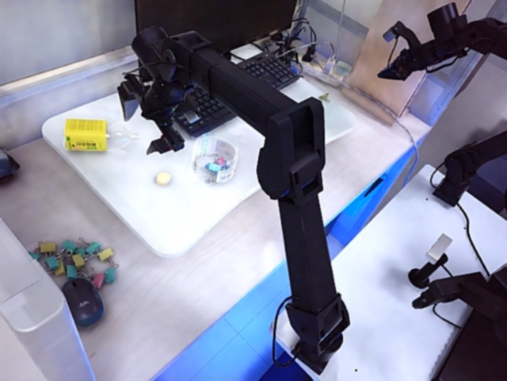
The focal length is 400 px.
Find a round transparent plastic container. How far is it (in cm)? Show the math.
Pixel: (200, 170)
Edges: (211, 183), (217, 132)
Size in pixels = sqrt((217 - 211)**2 + (183 - 132)**2) = 51 px
Real size ~ 11.9 cm
Depth = focal length * real size / size in pixels = 400 * 11.9 / 51 = 93.3 cm
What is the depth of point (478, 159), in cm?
95.7
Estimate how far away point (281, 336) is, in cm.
74.7
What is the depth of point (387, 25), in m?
1.136
